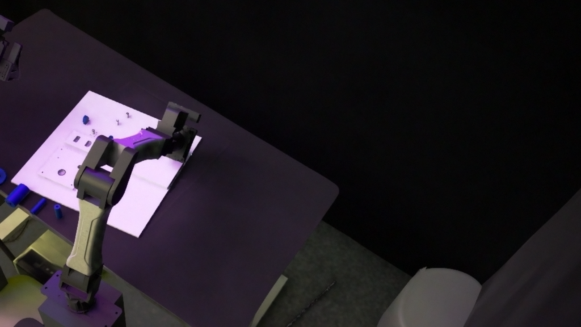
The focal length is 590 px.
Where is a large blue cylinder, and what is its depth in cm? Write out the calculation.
Location: (15, 198)
Opposite edges: (8, 204), (26, 185)
Span in the image = √((26 − 8)² + (204 − 185)²) = 26 px
Actual span ≈ 6.5 cm
Distance from the camera = focal length × actual span ÷ span in the image = 590 × 6.5 ÷ 26 = 147.5 cm
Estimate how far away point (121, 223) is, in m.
1.58
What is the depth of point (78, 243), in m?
1.30
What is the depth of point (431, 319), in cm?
208.3
